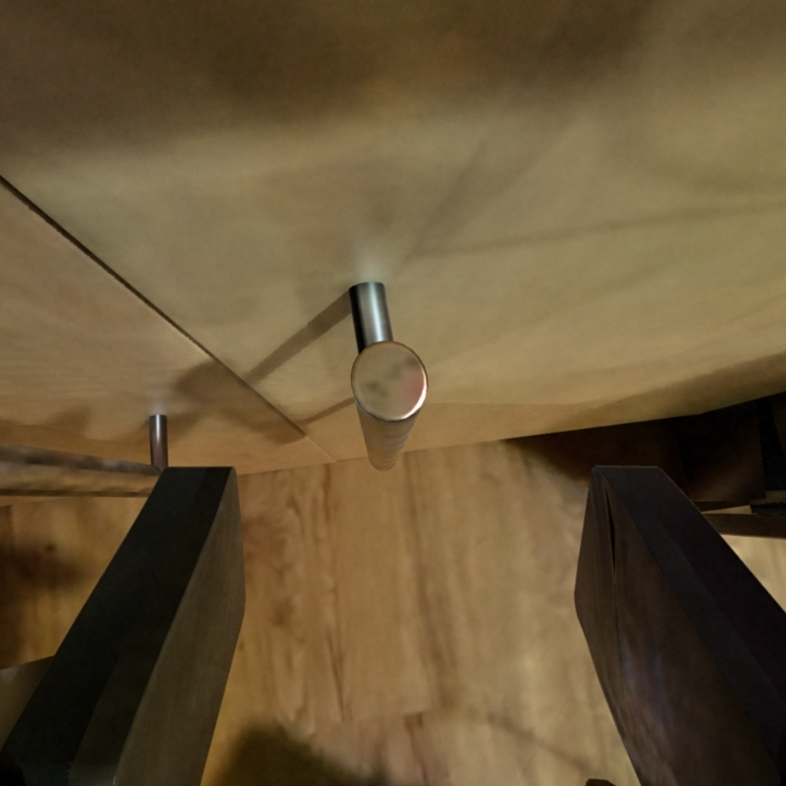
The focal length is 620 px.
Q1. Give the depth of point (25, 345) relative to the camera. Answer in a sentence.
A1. The depth is 14.3 cm.

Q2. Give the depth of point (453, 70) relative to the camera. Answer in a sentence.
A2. The depth is 6.7 cm.

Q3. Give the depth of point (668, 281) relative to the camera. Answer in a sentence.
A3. The depth is 15.7 cm.

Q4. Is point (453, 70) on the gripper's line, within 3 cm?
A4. no

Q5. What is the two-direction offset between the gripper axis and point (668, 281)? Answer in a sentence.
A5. You'd go 7.0 cm to the right and 1.0 cm up.

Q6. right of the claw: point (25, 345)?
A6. no

